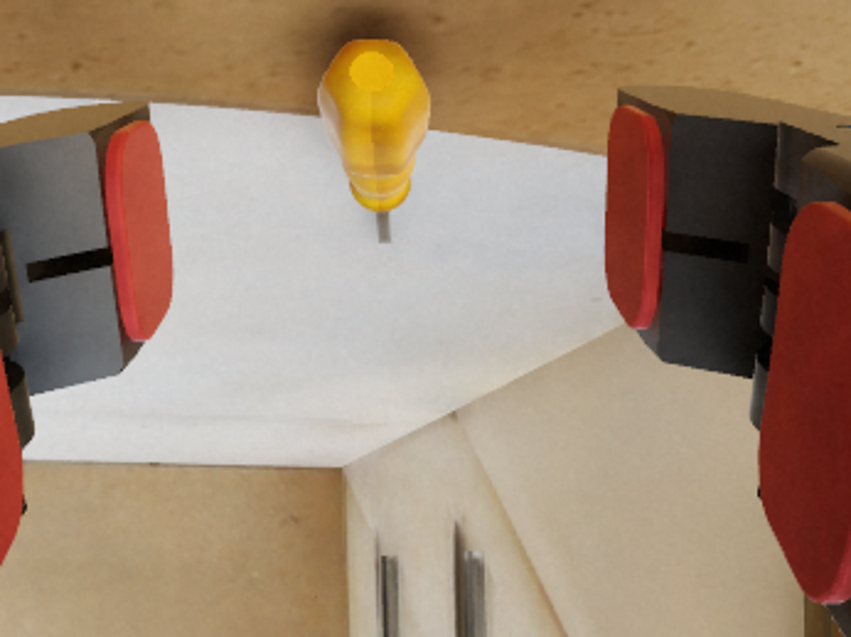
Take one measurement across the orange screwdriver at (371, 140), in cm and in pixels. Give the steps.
True size ~ 2.2 cm
Endpoints: (339, 154), (430, 117)
Size in pixels = sqrt((430 - 339)**2 + (154 - 117)**2) = 98 px
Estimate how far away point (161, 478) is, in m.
0.989
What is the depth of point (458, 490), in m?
0.717
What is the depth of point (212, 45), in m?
0.198
